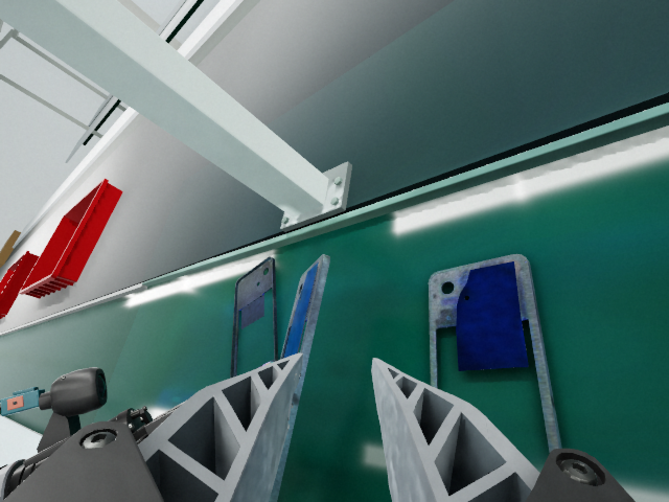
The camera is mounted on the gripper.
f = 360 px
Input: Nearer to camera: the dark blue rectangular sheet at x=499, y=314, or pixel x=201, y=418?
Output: pixel x=201, y=418
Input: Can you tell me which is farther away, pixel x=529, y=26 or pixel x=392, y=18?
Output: pixel x=392, y=18
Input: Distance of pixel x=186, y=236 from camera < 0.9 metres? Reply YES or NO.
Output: YES.
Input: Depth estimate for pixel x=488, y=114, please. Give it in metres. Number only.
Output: 0.324
